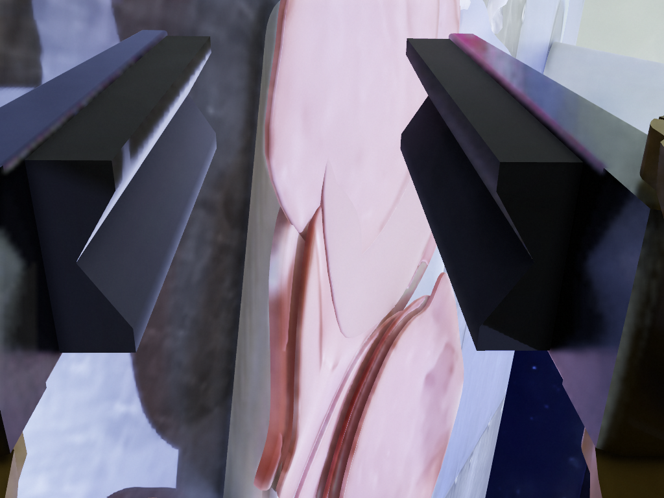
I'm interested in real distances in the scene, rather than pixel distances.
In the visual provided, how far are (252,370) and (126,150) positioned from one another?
152 mm

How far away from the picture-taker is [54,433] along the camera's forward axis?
15.3 cm

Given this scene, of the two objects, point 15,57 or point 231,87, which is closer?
point 15,57

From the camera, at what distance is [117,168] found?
6.3 centimetres

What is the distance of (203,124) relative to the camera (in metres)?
0.12

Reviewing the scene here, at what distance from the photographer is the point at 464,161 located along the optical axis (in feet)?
0.31

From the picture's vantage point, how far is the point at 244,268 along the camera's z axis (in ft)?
0.70

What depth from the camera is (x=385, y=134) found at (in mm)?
216

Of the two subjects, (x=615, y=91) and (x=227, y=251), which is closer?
(x=227, y=251)

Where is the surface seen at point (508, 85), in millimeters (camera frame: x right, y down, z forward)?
(22, -20, 87)

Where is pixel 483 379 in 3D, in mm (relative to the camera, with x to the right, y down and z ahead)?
(153, 132, 711)

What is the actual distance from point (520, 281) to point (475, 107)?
23 mm

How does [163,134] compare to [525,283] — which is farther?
[163,134]

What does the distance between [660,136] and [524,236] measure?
0.056ft

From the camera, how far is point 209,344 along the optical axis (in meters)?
0.20

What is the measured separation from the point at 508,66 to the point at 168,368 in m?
0.13

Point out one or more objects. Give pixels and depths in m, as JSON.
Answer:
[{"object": "ham slice", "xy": [415, 455], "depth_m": 0.303}]

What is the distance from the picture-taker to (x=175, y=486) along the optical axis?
0.20 meters
